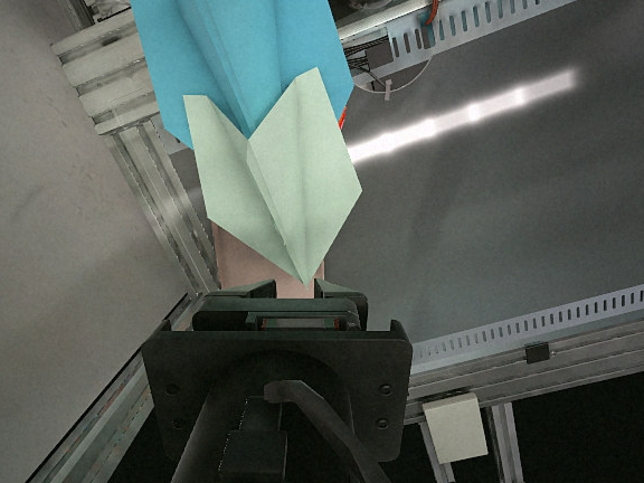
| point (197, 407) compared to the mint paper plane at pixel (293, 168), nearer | point (197, 407) |
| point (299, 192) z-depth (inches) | 9.8 |
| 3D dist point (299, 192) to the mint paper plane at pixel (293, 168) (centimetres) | 2.6 |
